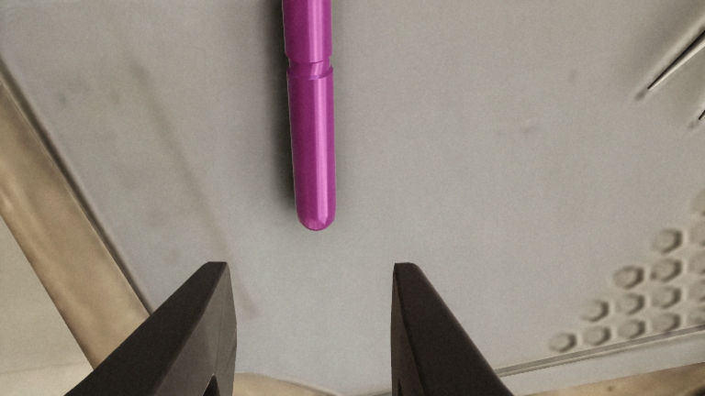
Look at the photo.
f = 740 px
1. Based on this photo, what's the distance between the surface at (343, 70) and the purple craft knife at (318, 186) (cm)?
2.1 cm
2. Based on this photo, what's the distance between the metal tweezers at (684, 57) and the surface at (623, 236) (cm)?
3.9 cm
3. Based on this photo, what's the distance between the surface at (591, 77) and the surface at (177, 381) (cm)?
8.7 cm
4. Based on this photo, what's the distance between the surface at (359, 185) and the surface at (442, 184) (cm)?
1.6 cm
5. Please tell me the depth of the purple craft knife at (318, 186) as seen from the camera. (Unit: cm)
12.8 cm
